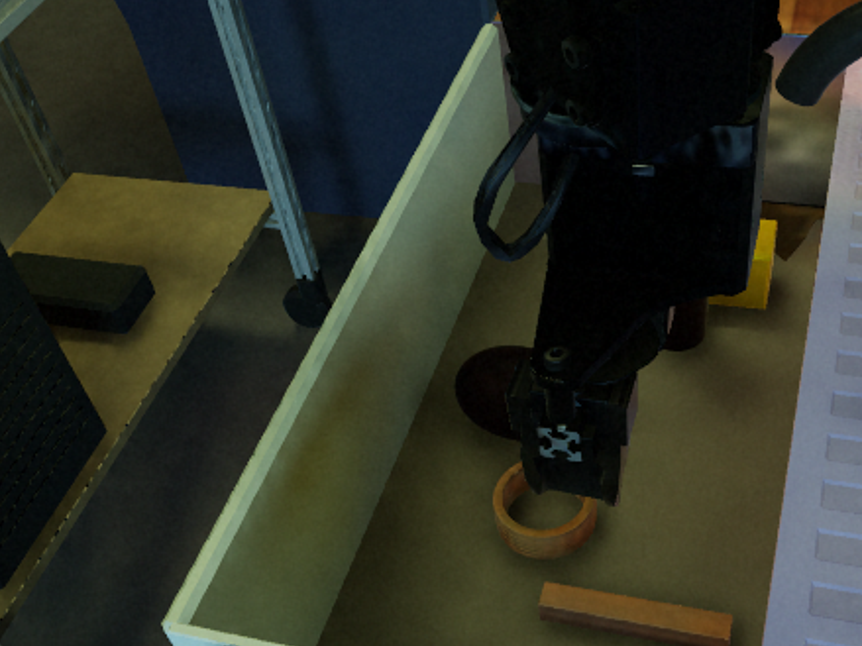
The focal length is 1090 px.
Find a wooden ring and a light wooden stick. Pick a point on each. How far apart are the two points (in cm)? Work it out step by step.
Wooden ring: at (533, 548), depth: about 41.8 cm
Light wooden stick: at (623, 619), depth: about 39.0 cm
Difference in the image plane: about 3.8 cm
Depth difference = 41.8 - 39.0 = 2.8 cm
Straight-line distance = sqrt(difference in the image plane^2 + depth difference^2) = sqrt(3.8^2 + 2.8^2) = 4.7 cm
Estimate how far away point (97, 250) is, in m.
1.043
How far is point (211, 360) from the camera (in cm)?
117.7
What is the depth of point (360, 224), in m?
1.306
